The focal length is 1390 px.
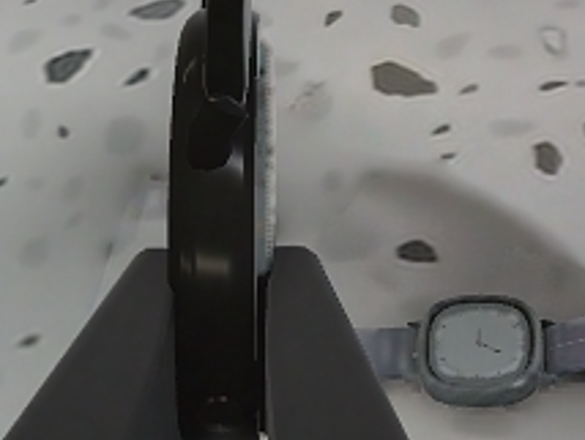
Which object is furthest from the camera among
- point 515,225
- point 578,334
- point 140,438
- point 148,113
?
point 148,113

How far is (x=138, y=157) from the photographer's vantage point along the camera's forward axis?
1.477 ft

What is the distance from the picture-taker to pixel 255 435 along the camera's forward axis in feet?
0.327

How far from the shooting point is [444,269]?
397 mm

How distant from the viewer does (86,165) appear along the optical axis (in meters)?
0.452

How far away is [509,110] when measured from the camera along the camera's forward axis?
435 millimetres

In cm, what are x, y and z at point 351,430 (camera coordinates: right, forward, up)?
(0.3, 7.5, -1.1)

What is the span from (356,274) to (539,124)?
78 mm

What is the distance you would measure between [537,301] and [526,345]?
0.070 feet

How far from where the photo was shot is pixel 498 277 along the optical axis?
15.44 inches

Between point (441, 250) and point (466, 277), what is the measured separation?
1.3cm

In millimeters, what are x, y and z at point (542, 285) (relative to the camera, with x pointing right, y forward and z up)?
(69, 388, -18)

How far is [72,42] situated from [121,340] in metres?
0.422

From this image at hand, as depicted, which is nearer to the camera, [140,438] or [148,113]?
[140,438]

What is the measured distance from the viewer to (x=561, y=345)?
14.40 inches

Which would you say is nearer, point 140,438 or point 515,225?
point 140,438

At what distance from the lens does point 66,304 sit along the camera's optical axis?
1.357 ft
